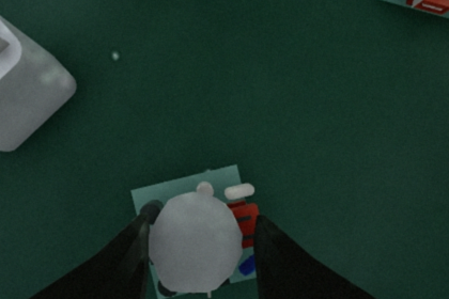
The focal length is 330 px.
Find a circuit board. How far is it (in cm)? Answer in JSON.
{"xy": [204, 207], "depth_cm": 11.1}
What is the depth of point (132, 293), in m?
0.099
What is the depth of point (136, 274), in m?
0.102
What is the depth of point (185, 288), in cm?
11.2
